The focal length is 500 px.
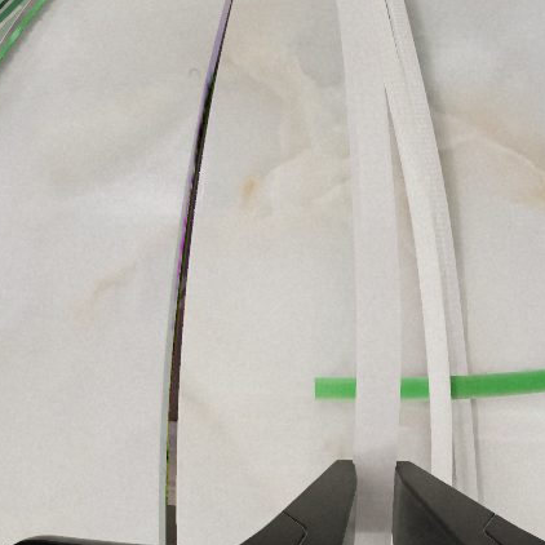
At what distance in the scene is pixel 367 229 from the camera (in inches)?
4.22

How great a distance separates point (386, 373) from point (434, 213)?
5.32 inches

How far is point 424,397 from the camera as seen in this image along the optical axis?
200 mm

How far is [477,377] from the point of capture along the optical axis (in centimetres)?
19.8

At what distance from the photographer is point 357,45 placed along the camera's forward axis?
0.12m

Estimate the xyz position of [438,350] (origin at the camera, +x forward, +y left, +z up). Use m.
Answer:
(0.202, -0.071, -0.032)

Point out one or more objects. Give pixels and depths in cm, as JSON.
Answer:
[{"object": "white strip", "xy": [388, 327], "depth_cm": 10.1}]

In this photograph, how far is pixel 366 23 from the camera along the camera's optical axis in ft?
0.41

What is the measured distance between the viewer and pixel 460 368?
201 millimetres

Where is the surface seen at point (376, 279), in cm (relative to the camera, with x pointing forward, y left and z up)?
(10.4, -2.2, -0.1)

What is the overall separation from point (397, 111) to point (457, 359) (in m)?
0.12

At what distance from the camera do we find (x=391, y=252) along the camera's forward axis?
4.12 inches

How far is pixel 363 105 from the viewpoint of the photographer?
116 millimetres

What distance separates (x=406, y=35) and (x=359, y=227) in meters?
0.18
